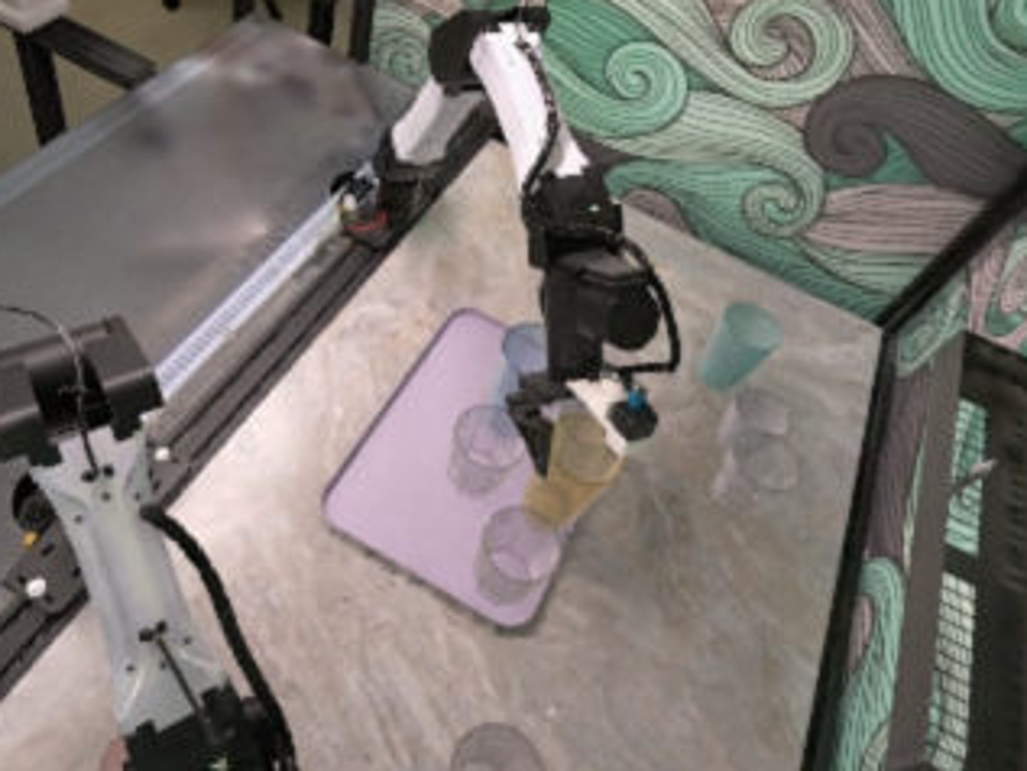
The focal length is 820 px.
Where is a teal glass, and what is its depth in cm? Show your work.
Position in the image: (724, 370)
Edges: (700, 380), (767, 312)
Size in the image = sqrt((767 - 700)^2 + (380 - 312)^2) = 95 px
True size ≈ 12.8 cm
Distance = focal length * true size / size in the image = 820 * 12.8 / 95 = 110.5 cm
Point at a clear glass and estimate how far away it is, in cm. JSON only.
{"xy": [481, 474], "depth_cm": 89.4}
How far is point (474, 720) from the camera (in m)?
0.805
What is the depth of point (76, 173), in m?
1.169
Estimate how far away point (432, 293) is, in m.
1.154
